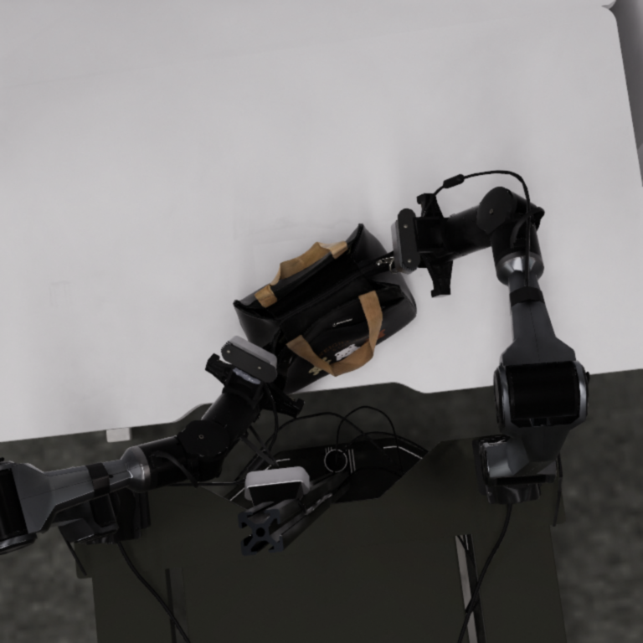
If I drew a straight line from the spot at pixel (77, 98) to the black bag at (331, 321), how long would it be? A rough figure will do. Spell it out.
sixty-two centimetres
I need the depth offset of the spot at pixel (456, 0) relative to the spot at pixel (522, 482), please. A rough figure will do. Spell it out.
twenty-nine centimetres
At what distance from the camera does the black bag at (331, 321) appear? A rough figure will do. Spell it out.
one hundred forty centimetres
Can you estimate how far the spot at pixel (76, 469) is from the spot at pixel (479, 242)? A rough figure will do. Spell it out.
fifty-seven centimetres
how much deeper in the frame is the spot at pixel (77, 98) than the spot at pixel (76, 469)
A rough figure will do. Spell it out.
fifty-two centimetres
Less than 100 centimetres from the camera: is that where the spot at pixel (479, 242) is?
no
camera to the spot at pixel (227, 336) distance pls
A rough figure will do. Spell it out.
one hundred fifty-seven centimetres
